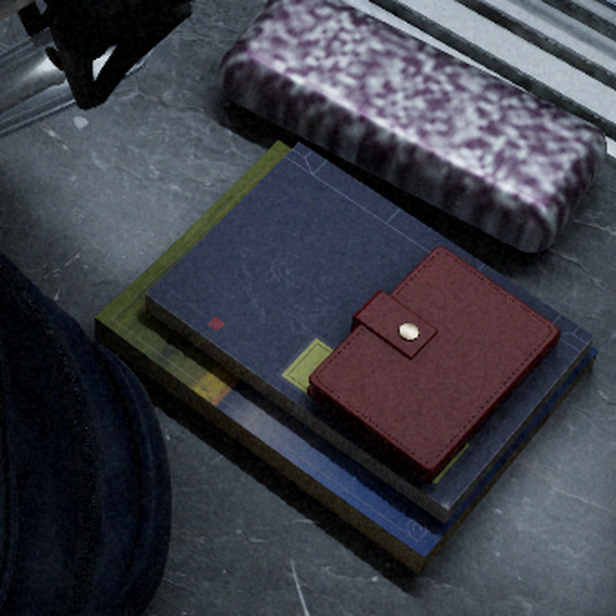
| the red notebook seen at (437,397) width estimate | 81 millimeters |
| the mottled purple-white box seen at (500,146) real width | 78 millimeters |
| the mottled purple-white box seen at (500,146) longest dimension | 197 millimeters |
